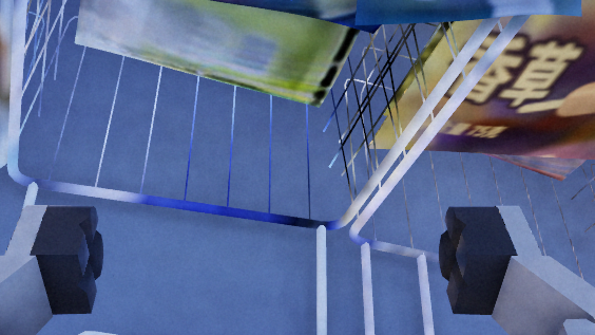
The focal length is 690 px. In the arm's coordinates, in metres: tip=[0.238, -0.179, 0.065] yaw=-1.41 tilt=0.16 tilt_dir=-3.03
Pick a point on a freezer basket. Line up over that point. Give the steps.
Freezer basket: at (377, 175)
Where the gripper would land: above the picture
Gap right in the picture ~ 0.057 m
Gap up in the picture ~ -0.139 m
Picture right, in the arm's axes = (cos(yaw), sin(yaw)) = (cos(-1.41), sin(-1.41)) = (0.160, -0.987)
Picture up, in the arm's axes = (-sin(yaw), cos(yaw)) = (0.987, 0.160)
Move = gap right * picture right + gap up * picture up = 0.057 * (0.160, -0.987) + (-0.139) * (0.987, 0.160) = (-0.128, -0.078) m
Goal = tip + move = (0.238, -0.179) + (-0.128, -0.078) = (0.110, -0.257) m
Distance to move = sqrt((-0.128)**2 + (-0.078)**2) = 0.150 m
Lined up to begin with (within 0.02 m)? 0.150 >= 0.02, so no
